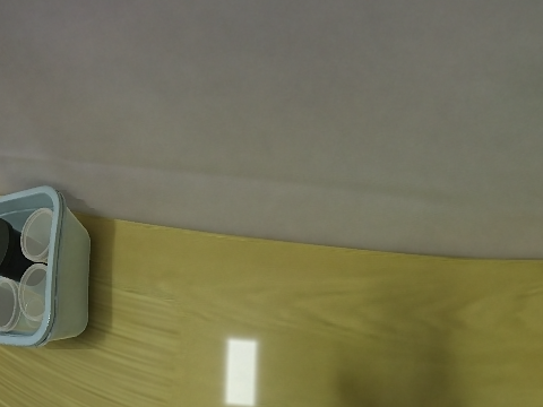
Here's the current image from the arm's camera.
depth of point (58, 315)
It's about 24.8 cm away.
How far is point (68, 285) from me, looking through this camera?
Looks like 28.3 cm.
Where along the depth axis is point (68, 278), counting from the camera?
It's about 28.5 cm away.
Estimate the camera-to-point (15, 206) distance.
It's roughly 30.7 cm from the lens.
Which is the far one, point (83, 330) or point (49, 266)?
Point (83, 330) is the more distant one.
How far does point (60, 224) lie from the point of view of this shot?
About 27.8 cm from the camera.
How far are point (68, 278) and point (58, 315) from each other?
Close to 4.6 cm.
